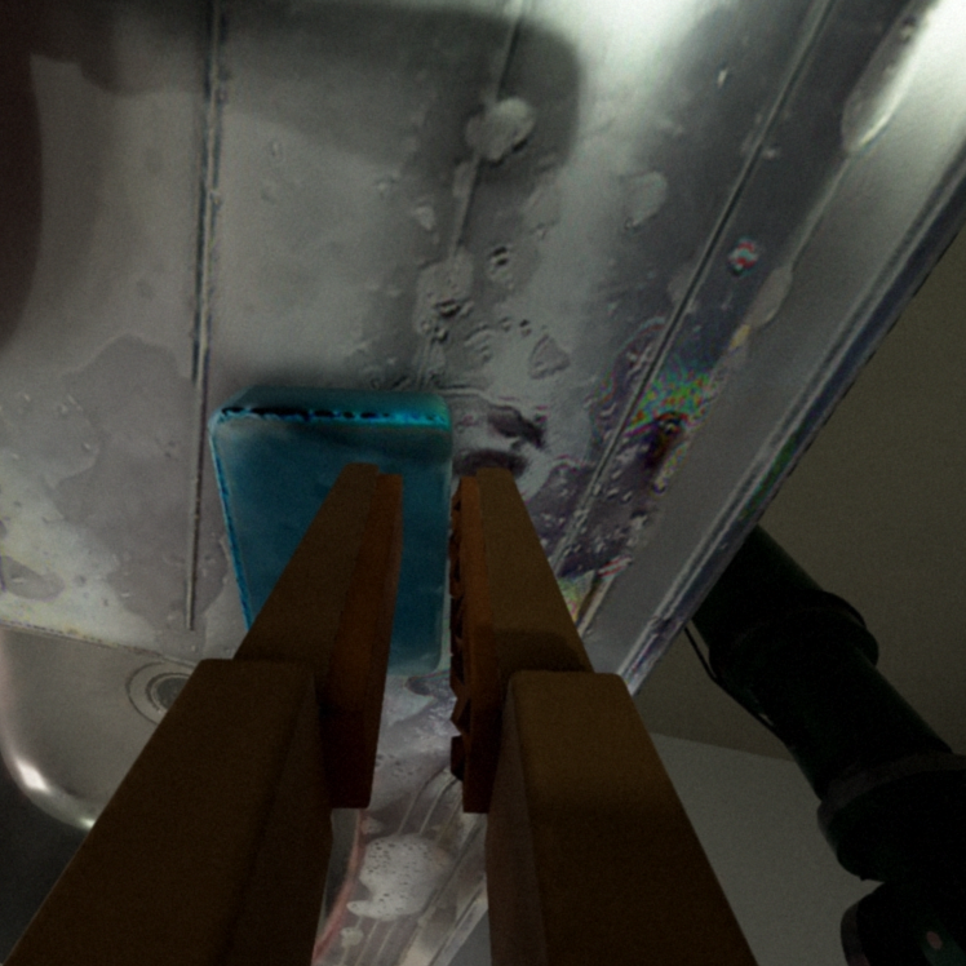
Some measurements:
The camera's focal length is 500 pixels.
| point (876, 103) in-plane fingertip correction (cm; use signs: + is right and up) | [11.1, 5.8] |
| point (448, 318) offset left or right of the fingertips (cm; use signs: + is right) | 0.3 |
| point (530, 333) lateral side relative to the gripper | right |
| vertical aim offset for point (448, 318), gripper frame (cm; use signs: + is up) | 0.5 |
